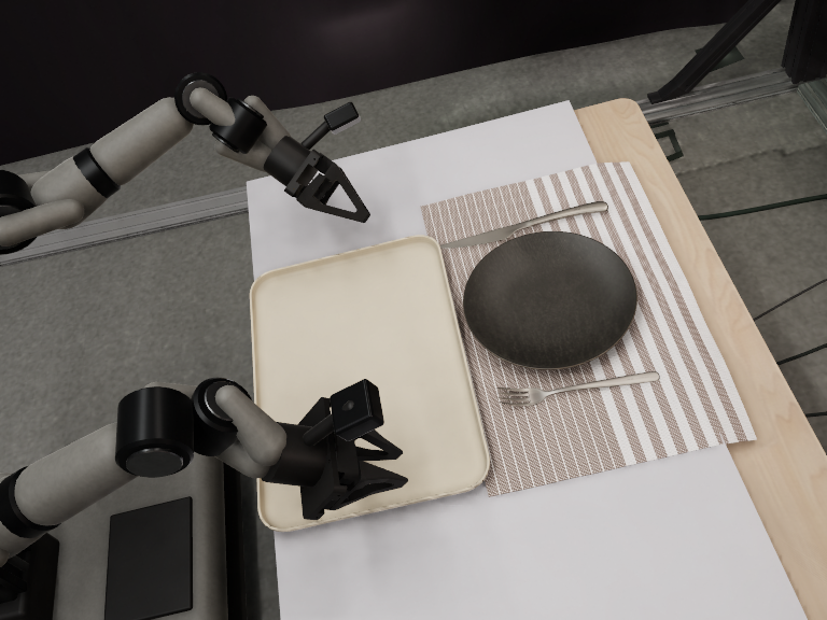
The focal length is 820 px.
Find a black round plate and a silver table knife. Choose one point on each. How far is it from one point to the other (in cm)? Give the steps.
Black round plate: pixel (541, 319), depth ≈ 99.9 cm
Silver table knife: pixel (591, 206), depth ≈ 109.1 cm
Gap in the image plane ≈ 17.1 cm
Depth gap = 109.1 - 99.9 = 9.2 cm
Straight-line distance = √(gap in the image plane² + depth gap²) = √(17.1² + 9.2²) = 19.4 cm
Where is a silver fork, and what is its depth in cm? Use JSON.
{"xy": [631, 379], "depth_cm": 93.3}
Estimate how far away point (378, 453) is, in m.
0.837
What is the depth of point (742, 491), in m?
0.842
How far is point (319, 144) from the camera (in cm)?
221.7
